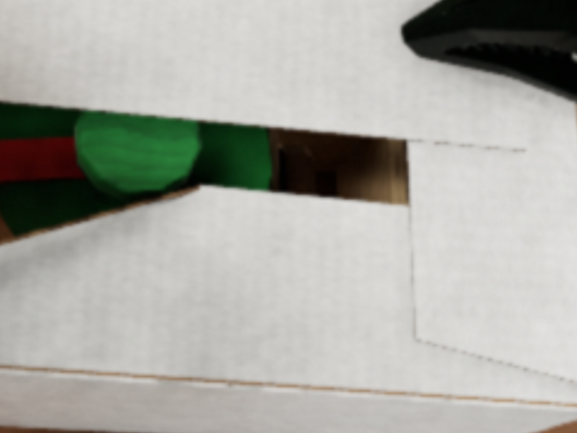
[request] What's the camera depth reading for pixel [99, 354]?
a: 13.7 inches
b: 8.2 inches
[reply] a: 13.7 inches
[request] what depth is the carton @ [219, 32] at
a: 30.0 inches
b: 15.2 inches
[reply] b: 15.2 inches
[request] Between pixel [438, 104] and pixel [554, 25], what's closest to the camera?
a: pixel [438, 104]
b: pixel [554, 25]
[reply] b: pixel [554, 25]
[request] Measure how far pixel [554, 25] and the carton @ [219, 32] are from each other.
a: 4.4 inches
b: 1.6 inches
c: 2.7 inches
[reply] a: 4.4 inches
[request] What's the camera depth reading for pixel [395, 417]?
a: 15.7 inches
b: 23.4 inches
[reply] a: 15.7 inches
